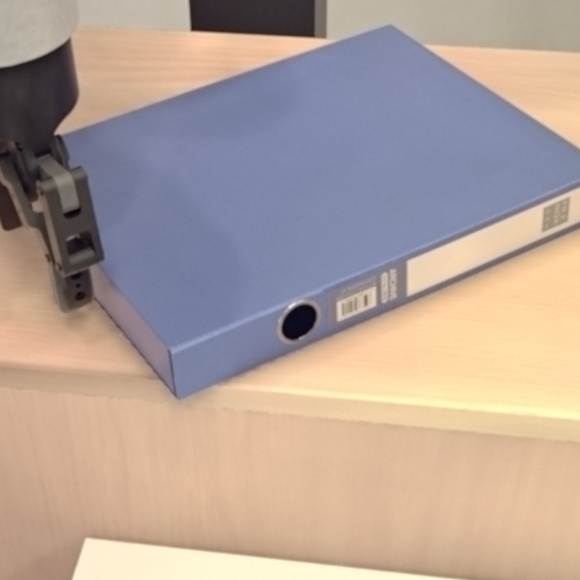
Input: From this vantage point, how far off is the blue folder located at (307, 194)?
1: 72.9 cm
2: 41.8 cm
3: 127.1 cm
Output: 1
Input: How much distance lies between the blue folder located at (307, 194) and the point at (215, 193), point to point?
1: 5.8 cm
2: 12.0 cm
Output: 1
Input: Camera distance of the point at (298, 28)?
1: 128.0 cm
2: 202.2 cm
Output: 1
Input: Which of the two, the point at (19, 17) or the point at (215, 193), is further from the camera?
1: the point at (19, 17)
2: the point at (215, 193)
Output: 2
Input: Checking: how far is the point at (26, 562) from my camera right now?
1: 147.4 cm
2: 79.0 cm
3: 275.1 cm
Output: 2
